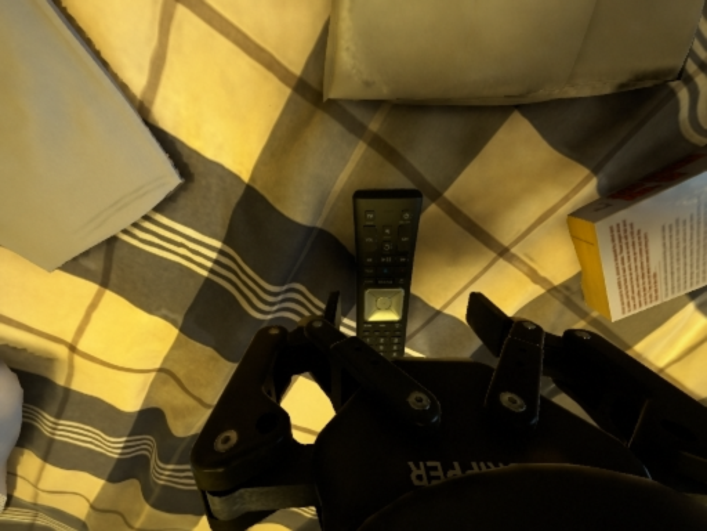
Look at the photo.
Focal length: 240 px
Operator: Lining up with the thick rectangular block at (623, 274) — what's the left/right and up/down move for the gripper? Report lengths in inches. Answer in a sentence.
Robot: The lateral and vertical move bringing the gripper in line with the thick rectangular block at (623, 274) is 7 in to the right and 0 in up.
Operator: Lining up with the surface at (91, 255) — what's the left/right and up/down move for the gripper? Report lengths in inches. Answer in a sentence.
Robot: The lateral and vertical move bringing the gripper in line with the surface at (91, 255) is 10 in to the left and 1 in up.
Operator: Lining up with the surface at (283, 127) — what's the left/right and up/down move for the gripper? Report lengths in inches. Answer in a sentence.
Robot: The lateral and vertical move bringing the gripper in line with the surface at (283, 127) is 3 in to the left and 4 in up.
Operator: The remote control at (391, 282): nearer than 2 in to the end effector's fingertips?
Robot: Yes
Operator: From the wrist camera view, how far is the surface at (57, 271) from the fingertips? Report lengths in inches. Answer in a sentence.
Robot: The distance from the fingertips to the surface at (57, 271) is 12 in.
Operator: The thick rectangular block at (623, 274) — depth? Report lengths in inches. Answer in a sentence.
Robot: The camera depth at the thick rectangular block at (623, 274) is 8 in.
